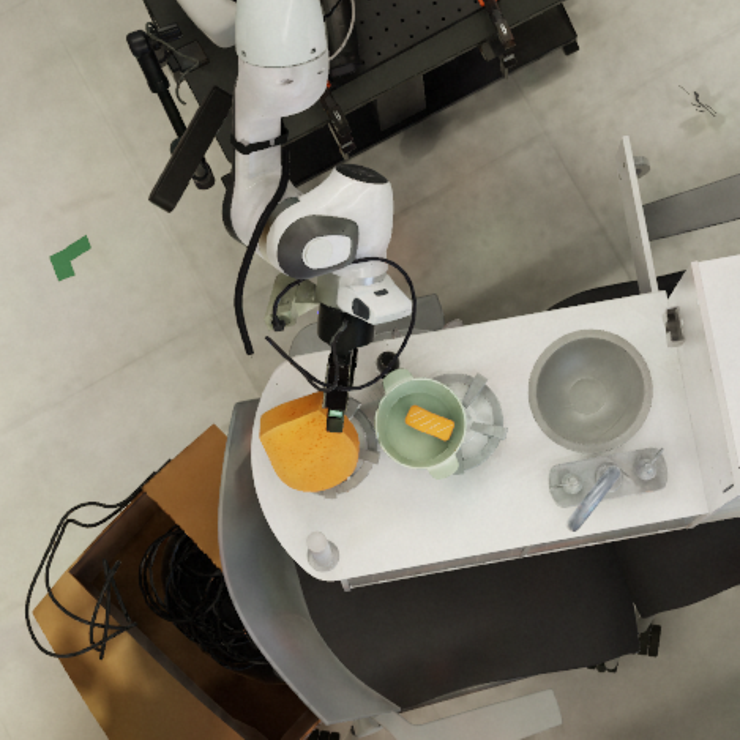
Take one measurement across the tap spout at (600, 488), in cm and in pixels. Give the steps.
True span ≈ 10.2 cm
Endpoints: (569, 529), (617, 467)
Span in pixels = √((617 − 569)² + (529 − 467)²) = 78 px
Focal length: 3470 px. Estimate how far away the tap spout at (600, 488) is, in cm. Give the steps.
Depth = focal length × true span / span in pixels = 3470 × 10.2 / 78 = 453.8 cm
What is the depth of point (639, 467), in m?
4.531
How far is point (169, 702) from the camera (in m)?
5.118
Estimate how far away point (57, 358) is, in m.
5.539
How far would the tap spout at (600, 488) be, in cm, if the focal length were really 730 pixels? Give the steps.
Depth = focal length × true span / span in pixels = 730 × 10.2 / 78 = 95.5 cm
